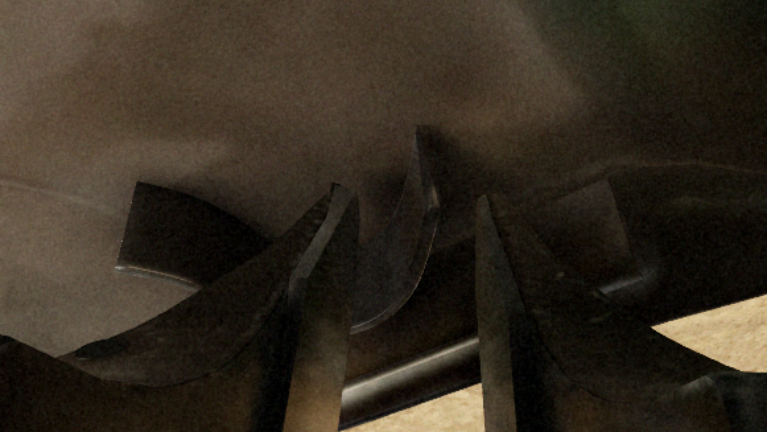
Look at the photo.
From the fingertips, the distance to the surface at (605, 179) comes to 4.2 cm.
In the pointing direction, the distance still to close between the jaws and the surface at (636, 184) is 0.7 cm.
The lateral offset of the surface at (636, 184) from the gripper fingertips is 4.6 cm right.
